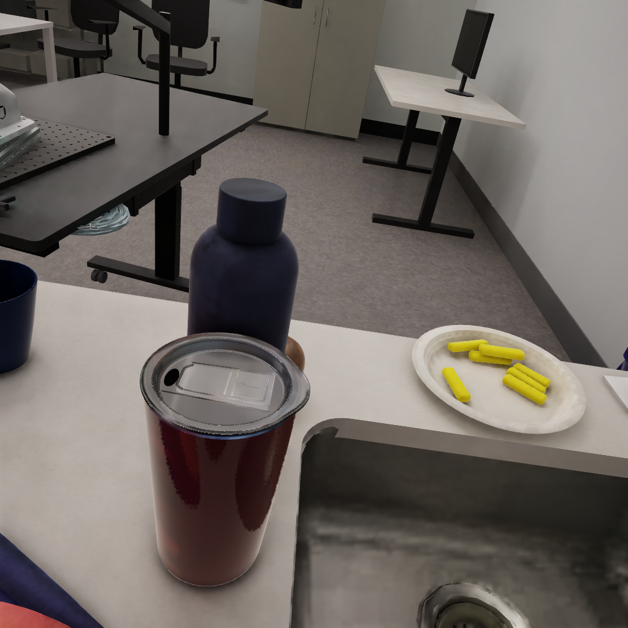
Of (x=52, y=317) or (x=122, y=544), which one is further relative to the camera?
(x=52, y=317)

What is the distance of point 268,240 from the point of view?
0.331 meters

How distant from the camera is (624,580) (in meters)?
0.561

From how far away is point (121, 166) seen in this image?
1.091m

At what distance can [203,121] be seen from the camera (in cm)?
151.1

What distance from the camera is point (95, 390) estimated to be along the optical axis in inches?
18.52

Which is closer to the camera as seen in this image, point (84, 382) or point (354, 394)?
point (84, 382)

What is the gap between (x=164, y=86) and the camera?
124.8cm

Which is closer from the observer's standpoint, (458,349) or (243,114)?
(458,349)

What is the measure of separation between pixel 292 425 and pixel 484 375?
1.161 ft

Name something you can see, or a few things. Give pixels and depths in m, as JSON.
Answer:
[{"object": "toy fry", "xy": [501, 352], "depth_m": 0.595}, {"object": "red tumbler", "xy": [195, 523], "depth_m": 0.298}]

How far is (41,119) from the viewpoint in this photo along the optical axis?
4.010 feet

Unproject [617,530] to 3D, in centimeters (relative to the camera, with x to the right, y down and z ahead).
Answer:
(32.6, 23.2, 56.6)

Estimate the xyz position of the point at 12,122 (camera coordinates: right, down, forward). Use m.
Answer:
(-0.570, -0.363, 0.999)

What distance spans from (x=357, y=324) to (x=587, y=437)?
1.747 m

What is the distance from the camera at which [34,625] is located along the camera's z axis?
26.5 centimetres

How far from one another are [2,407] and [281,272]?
0.278 metres

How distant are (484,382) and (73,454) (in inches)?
16.04
